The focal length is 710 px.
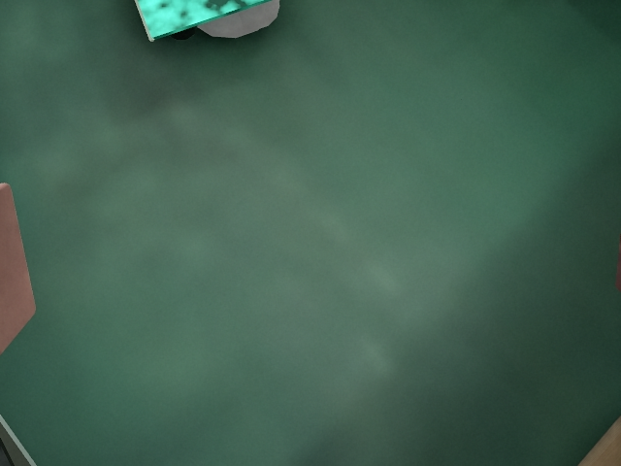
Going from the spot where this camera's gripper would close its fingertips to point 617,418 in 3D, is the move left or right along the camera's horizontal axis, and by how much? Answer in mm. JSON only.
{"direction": "right", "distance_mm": 80}

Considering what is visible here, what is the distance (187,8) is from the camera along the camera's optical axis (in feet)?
0.691

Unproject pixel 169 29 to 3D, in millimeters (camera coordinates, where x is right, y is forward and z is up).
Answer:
(-42, 208, 60)

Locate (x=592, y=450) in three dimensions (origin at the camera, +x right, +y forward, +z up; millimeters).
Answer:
(72, 180, -55)

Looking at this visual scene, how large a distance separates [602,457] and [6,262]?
0.131 metres

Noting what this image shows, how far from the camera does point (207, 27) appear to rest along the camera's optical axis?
0.736 feet

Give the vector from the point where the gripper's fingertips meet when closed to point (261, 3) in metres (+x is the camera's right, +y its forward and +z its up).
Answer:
(-0.016, 0.102, 0.064)

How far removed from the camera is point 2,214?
0.091 meters

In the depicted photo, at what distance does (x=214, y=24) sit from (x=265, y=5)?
17 mm

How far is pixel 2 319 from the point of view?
9.0 centimetres

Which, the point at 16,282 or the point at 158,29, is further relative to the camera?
the point at 158,29

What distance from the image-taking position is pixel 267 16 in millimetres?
221

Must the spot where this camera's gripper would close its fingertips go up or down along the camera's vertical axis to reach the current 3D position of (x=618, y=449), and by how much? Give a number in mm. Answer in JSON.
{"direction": "down", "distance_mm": 51}

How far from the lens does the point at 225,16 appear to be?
0.692 feet

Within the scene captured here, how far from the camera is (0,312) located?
0.292 feet

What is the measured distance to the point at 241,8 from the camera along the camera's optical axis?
210mm

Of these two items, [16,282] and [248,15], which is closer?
[16,282]

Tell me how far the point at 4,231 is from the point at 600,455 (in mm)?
136

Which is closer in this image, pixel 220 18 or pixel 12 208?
pixel 12 208

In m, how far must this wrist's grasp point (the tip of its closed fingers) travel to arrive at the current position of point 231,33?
0.133

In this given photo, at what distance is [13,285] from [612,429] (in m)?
0.149

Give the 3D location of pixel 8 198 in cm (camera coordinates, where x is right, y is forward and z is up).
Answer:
(-4.0, 9.3, 0.5)

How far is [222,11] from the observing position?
8.27 inches
